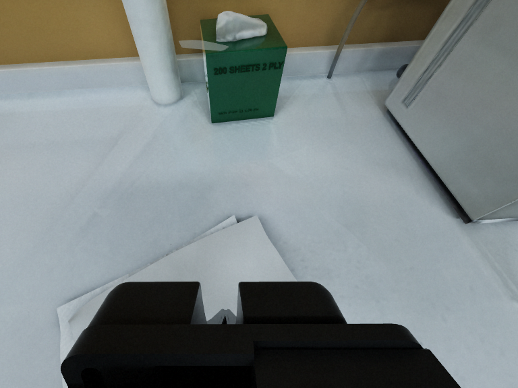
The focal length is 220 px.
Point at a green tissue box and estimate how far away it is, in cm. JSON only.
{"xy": [228, 67], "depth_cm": 31.8}
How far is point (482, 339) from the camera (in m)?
0.221
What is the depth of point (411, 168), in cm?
33.6
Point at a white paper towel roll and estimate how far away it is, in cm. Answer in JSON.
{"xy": [149, 15], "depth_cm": 31.0}
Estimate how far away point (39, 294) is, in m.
0.250
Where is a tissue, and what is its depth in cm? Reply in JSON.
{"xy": [255, 27], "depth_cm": 31.3}
